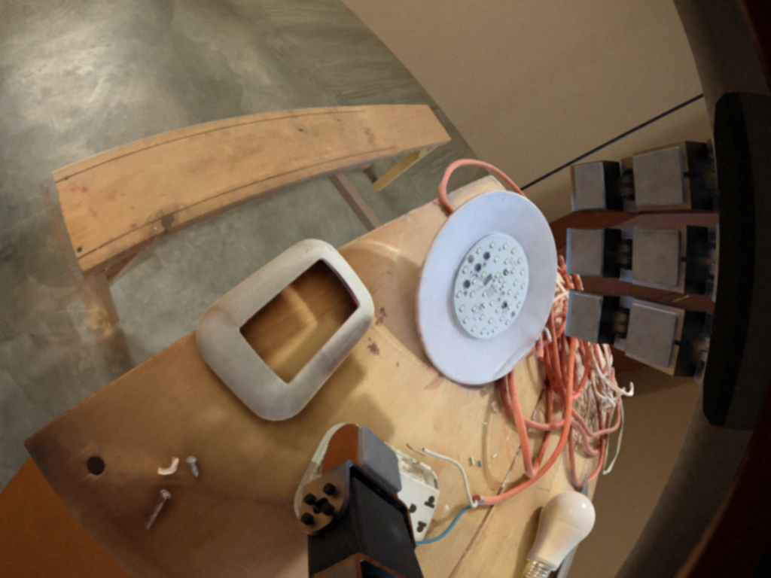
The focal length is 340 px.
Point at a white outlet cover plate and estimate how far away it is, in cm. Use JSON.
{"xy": [215, 348], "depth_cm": 13.3}
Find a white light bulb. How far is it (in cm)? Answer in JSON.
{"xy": [551, 547], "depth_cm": 22.1}
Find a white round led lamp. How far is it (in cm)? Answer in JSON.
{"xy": [499, 298], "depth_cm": 25.7}
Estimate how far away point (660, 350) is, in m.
0.119
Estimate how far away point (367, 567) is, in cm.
6.0
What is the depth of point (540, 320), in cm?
28.0
